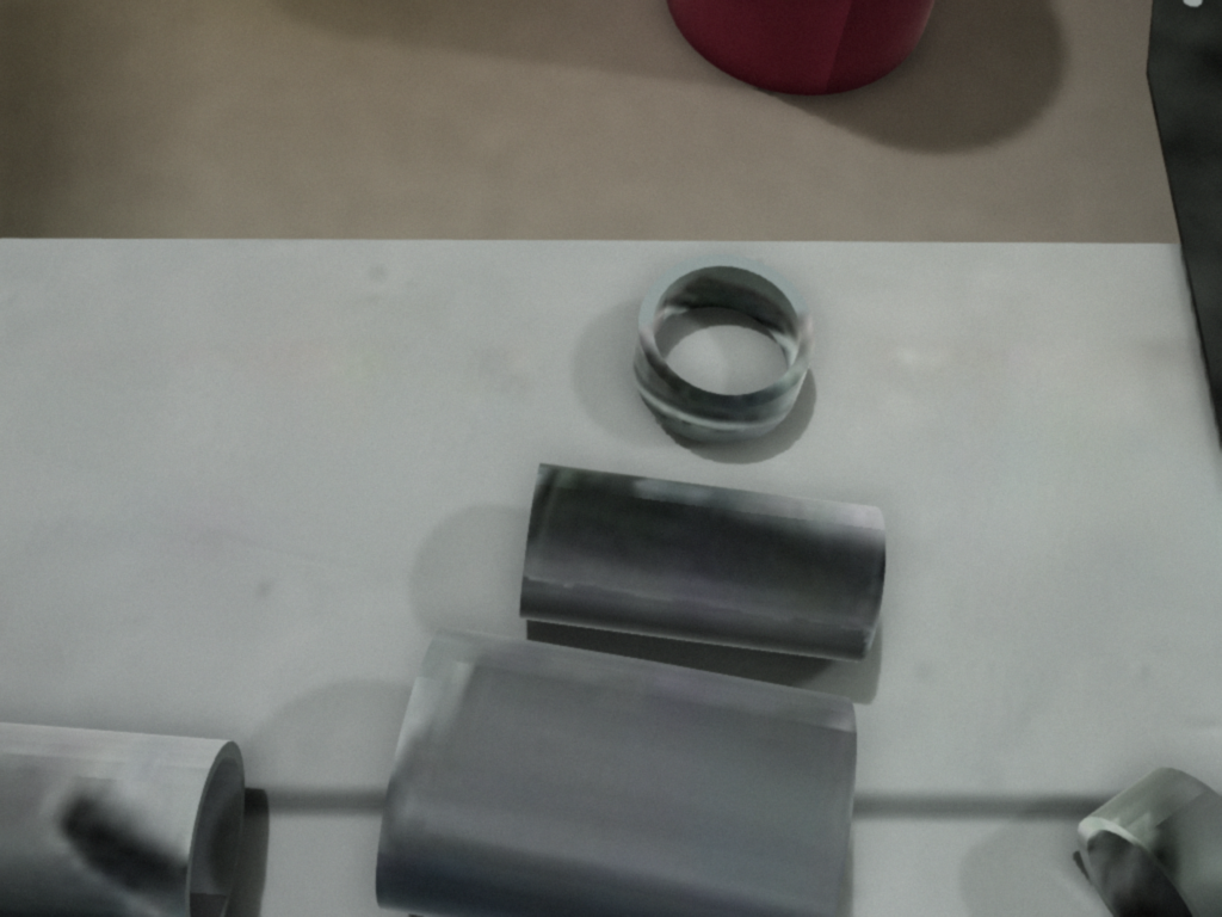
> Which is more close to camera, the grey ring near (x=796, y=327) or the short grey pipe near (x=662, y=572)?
Pretty sure it's the short grey pipe.
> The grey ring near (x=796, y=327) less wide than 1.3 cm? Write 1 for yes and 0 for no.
0
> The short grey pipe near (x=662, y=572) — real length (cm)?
Looks like 4.7 cm.
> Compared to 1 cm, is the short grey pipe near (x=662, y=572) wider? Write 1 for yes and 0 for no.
1
